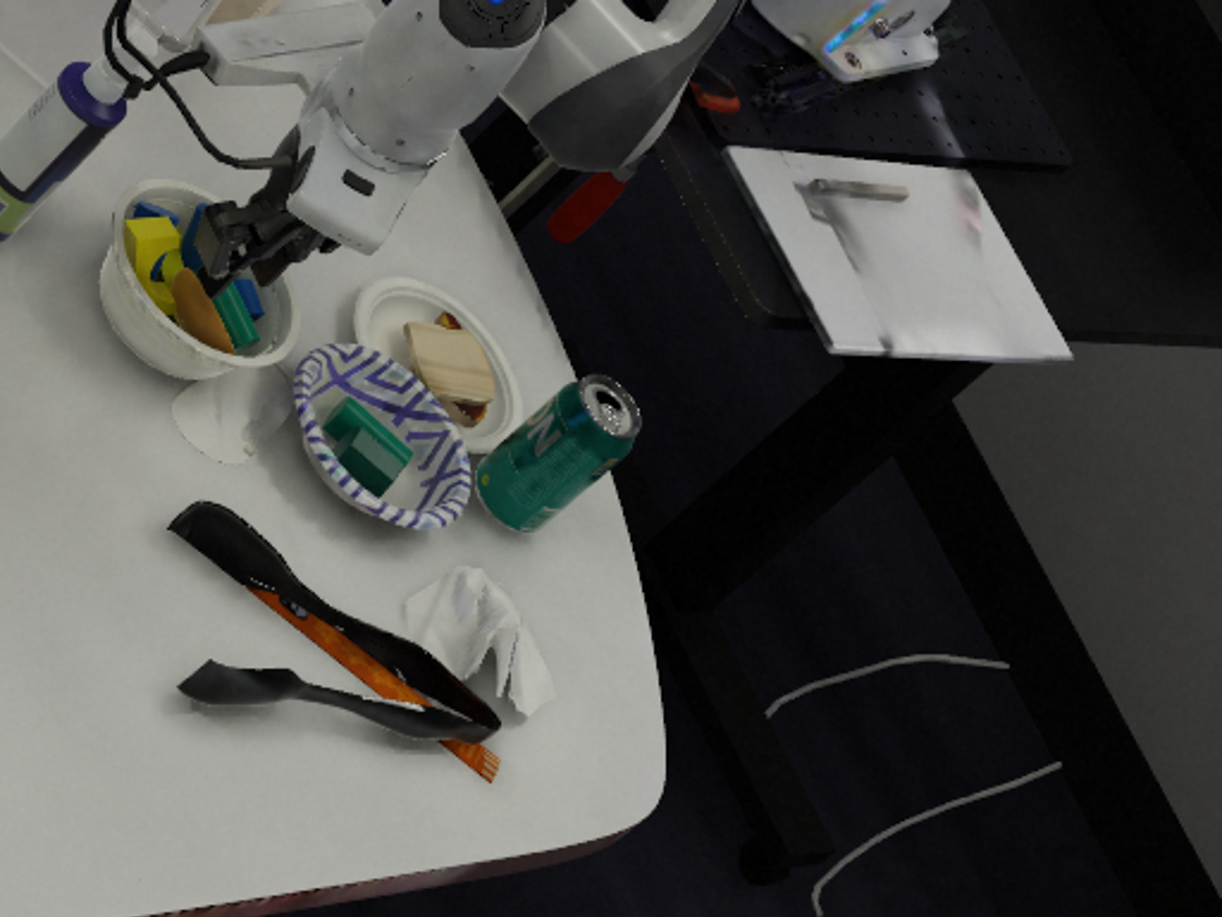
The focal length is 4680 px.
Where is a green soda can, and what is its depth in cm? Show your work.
Pixel: (535, 454)
Edge pixels: (489, 514), (627, 392)
Span in pixels = √((627 - 489)² + (514 - 392)²) = 184 px
Physical span ≈ 13.0 cm
Depth = focal length × physical span / span in pixels = 4680 × 13.0 / 184 = 330.7 cm
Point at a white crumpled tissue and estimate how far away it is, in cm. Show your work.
Pixel: (478, 610)
Edge pixels: (431, 585), (547, 701)
Span in pixels = √((547 - 431)² + (701 - 585)²) = 164 px
Physical span ≈ 11.4 cm
Depth = focal length × physical span / span in pixels = 4680 × 11.4 / 164 = 325.3 cm
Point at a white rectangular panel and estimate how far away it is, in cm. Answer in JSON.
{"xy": [896, 292], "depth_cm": 351.7}
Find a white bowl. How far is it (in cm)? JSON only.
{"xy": [158, 340], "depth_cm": 311.5}
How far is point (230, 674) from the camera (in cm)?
295.8
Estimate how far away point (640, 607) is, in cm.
335.4
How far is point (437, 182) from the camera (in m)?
3.50
